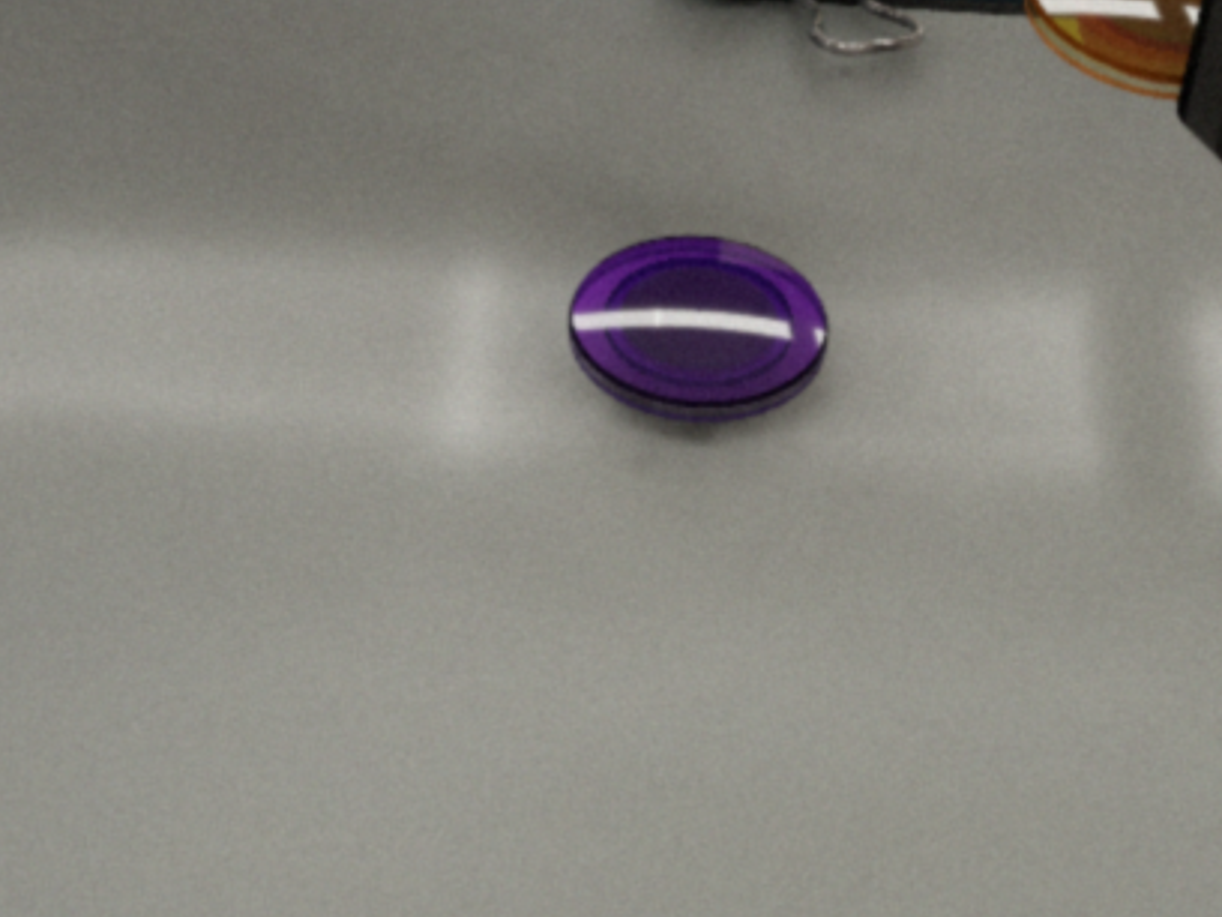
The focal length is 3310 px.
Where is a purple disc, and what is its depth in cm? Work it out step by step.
Position in the image: (720, 328)
Opposite edges: (569, 329), (828, 329)
Apparent size = 828 - 569 = 259 px
True size ≈ 3.0 cm
Distance from the camera = focal length * true size / apparent size = 3310 * 3.0 / 259 = 38.3 cm
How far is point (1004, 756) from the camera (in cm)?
34.8
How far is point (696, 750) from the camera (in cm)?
34.6
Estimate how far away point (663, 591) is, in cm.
36.1
